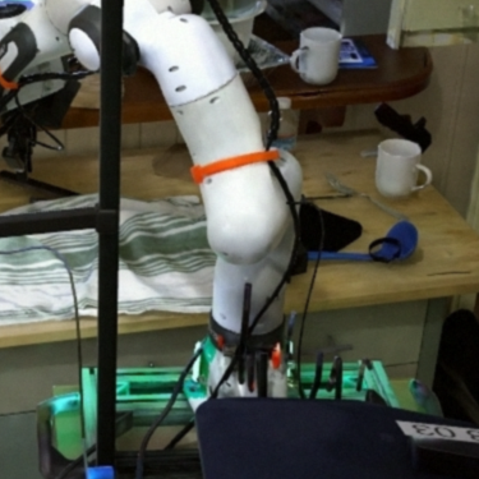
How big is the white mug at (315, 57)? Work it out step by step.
Real size ≈ 12.3 cm
Edge pixels: (312, 84), (319, 27)
Size in pixels = √((319 − 312)² + (84 − 27)²) = 57 px
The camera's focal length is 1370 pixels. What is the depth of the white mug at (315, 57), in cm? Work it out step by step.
Depth = focal length × real size ÷ size in pixels = 1370 × 12.3 ÷ 57 = 295.6 cm
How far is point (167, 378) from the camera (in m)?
2.234
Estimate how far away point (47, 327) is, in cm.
230.0
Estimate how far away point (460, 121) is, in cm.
312.1
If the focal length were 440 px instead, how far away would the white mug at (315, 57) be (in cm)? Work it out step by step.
Depth = focal length × real size ÷ size in pixels = 440 × 12.3 ÷ 57 = 94.9 cm
